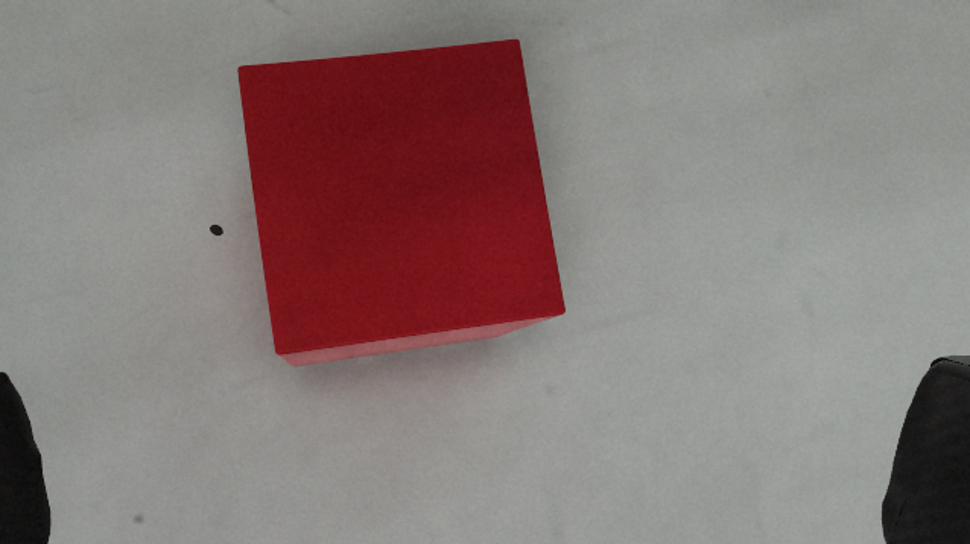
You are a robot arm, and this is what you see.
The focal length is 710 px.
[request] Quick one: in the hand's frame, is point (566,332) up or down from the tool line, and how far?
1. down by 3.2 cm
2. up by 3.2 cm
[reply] 1
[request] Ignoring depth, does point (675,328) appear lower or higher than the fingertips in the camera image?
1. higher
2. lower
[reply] 1
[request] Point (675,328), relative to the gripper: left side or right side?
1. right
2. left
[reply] 1
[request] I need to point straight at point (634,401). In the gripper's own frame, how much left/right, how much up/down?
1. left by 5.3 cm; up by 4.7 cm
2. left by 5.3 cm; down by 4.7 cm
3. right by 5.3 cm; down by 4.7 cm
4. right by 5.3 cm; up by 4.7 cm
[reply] 3
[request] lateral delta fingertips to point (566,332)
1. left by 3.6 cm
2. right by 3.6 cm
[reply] 2
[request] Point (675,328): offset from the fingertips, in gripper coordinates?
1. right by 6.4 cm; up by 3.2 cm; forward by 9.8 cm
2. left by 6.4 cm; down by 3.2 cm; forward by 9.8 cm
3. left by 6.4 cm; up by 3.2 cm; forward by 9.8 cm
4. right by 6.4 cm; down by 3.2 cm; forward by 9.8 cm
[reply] 4
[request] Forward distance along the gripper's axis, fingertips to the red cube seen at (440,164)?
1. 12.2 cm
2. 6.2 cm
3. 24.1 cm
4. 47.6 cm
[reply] 2
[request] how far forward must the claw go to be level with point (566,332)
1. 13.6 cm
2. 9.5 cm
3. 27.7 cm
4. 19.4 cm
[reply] 2
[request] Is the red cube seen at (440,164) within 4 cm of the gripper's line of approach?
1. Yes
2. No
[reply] 1
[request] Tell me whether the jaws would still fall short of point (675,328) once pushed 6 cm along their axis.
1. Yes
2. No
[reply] 1
